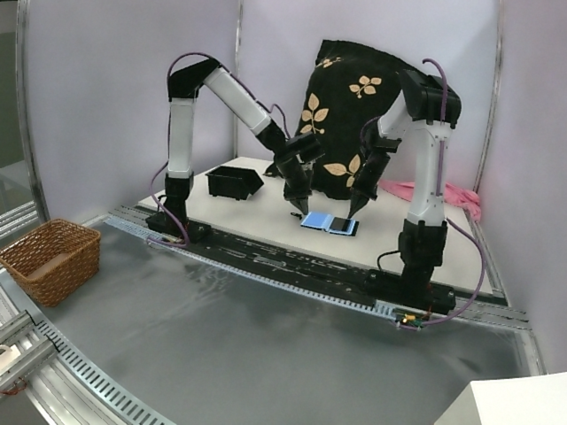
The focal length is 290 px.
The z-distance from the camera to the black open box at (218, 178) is 98.5 centimetres.
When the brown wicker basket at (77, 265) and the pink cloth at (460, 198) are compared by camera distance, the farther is the pink cloth.
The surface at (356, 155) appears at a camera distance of 103.4 centimetres.
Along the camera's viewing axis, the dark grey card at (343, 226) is 83.7 centimetres out.
